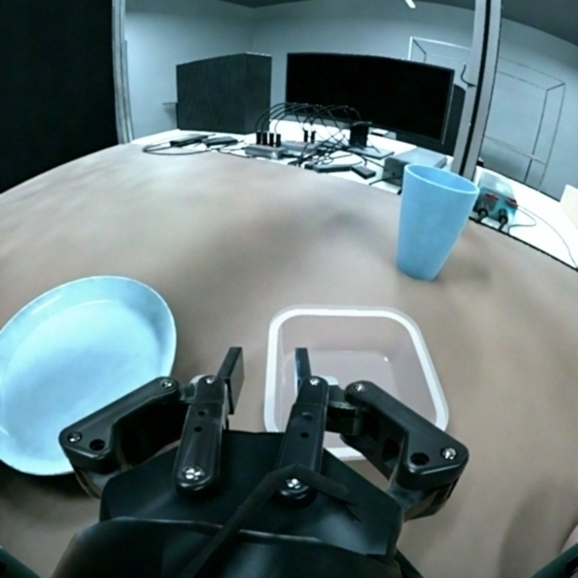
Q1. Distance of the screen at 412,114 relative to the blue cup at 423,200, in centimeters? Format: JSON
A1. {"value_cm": 62.0}

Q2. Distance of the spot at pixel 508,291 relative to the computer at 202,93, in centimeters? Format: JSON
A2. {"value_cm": 117.2}

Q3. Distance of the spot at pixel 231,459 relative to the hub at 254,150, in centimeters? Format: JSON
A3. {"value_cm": 71.3}

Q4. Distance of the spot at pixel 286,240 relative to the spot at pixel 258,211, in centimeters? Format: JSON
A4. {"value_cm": 9.4}

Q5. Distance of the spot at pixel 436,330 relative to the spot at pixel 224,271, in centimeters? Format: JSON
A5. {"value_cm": 21.6}

